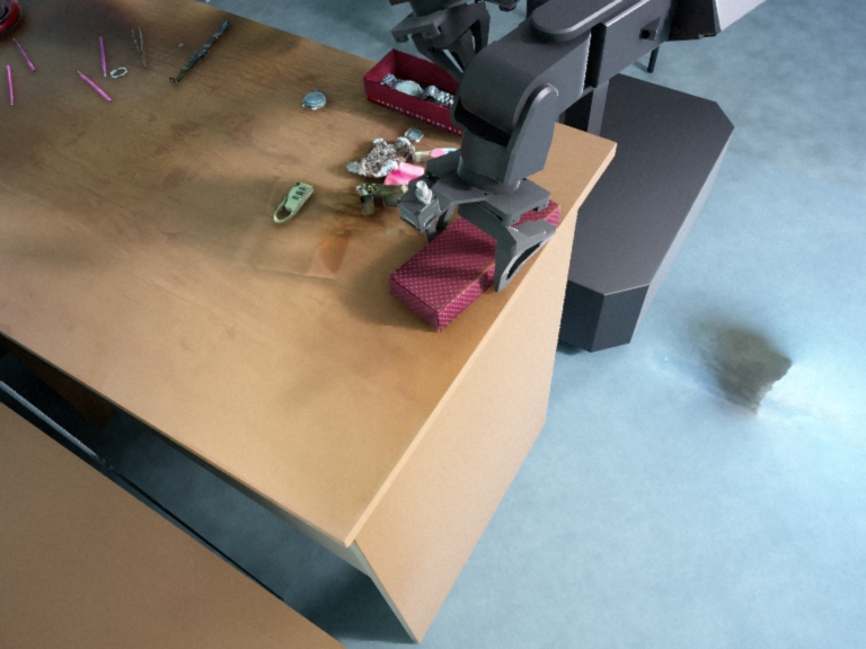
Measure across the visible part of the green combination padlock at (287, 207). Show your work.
Physical size ≈ 5.5 cm
Edges: (276, 222), (306, 184)
Size in pixels = √((306 − 276)² + (222 − 184)²) = 48 px
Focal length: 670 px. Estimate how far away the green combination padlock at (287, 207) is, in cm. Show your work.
Distance from the camera = focal length × physical size / size in pixels = 670 × 5.5 / 48 = 76.8 cm
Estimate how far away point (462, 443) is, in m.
0.816
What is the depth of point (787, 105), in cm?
181.9
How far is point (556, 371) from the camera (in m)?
1.424
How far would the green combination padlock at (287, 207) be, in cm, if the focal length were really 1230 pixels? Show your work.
Distance from the camera = focal length × physical size / size in pixels = 1230 × 5.5 / 48 = 140.9 cm
